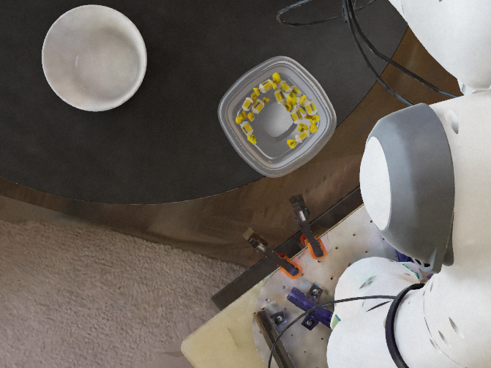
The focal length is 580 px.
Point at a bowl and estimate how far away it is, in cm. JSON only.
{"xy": [81, 58], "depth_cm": 97.9}
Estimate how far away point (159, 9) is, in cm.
98.5
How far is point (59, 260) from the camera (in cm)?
175.5
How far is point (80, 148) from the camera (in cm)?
100.5
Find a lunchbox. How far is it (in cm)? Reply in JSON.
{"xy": [271, 124], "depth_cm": 101.8}
